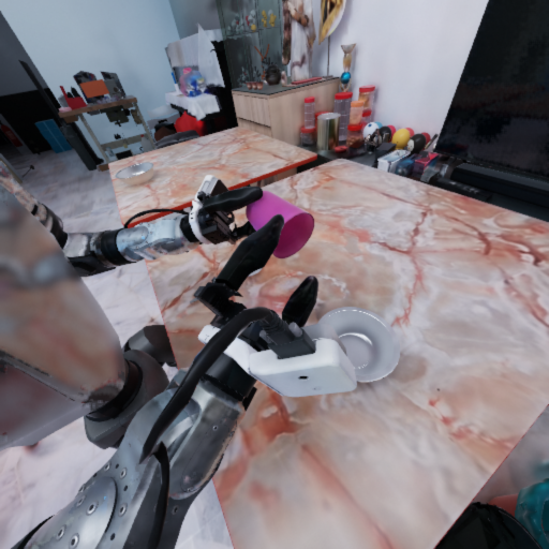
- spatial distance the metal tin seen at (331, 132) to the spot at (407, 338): 147.6 cm.
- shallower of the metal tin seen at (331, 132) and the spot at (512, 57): The spot at (512, 57).
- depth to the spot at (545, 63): 76.4 cm.
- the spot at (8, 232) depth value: 18.7 cm.
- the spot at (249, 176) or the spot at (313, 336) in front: The spot at (313, 336).
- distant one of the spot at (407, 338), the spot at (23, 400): The spot at (407, 338).
